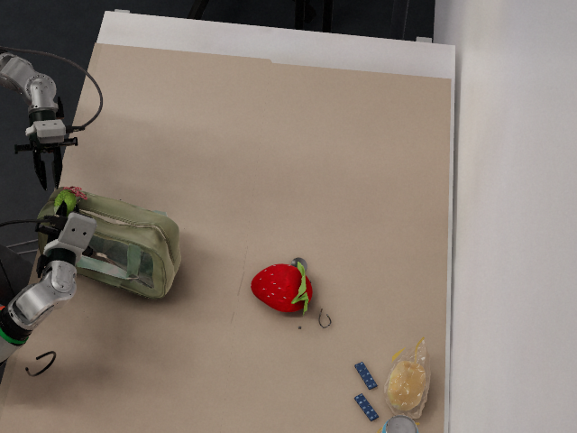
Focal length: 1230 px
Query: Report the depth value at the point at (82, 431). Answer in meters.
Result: 2.12
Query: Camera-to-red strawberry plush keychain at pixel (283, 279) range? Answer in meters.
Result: 2.25
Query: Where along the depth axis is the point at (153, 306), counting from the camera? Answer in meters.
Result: 2.27
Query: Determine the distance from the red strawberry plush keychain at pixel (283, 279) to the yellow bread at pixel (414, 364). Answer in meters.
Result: 0.29
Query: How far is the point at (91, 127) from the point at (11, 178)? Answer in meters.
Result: 0.95
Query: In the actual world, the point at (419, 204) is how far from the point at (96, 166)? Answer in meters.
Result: 0.65
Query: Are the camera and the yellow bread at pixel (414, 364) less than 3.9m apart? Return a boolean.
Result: True
